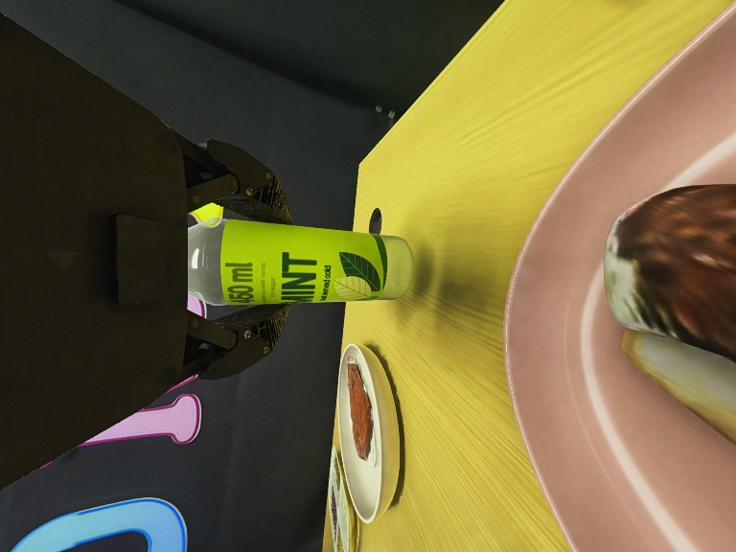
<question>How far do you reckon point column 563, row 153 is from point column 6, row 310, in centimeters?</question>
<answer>about 19.5 cm</answer>
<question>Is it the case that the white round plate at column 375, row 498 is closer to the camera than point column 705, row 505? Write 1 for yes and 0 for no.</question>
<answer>0</answer>
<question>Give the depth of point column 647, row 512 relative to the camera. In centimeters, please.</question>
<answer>about 7.7 cm</answer>
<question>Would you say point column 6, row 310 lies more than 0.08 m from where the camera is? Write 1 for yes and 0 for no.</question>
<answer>0</answer>
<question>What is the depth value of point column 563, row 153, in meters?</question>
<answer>about 0.114 m</answer>
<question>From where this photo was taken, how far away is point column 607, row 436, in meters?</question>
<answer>about 0.088 m</answer>
